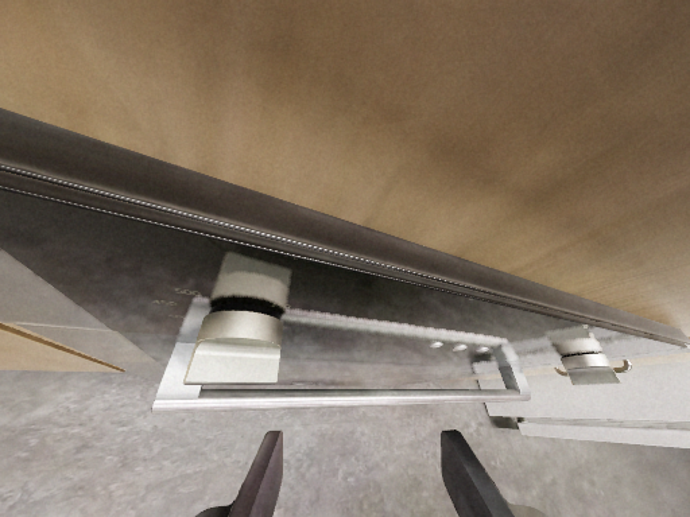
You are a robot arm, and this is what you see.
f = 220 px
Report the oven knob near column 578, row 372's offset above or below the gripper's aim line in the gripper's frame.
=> down: 4.2 centimeters
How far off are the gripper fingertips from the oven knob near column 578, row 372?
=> 29.6 centimeters
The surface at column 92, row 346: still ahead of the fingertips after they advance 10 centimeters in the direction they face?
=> no
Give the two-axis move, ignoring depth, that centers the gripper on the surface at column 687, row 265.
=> right: 20.1 centimeters and up: 7.8 centimeters
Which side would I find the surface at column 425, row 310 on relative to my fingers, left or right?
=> right
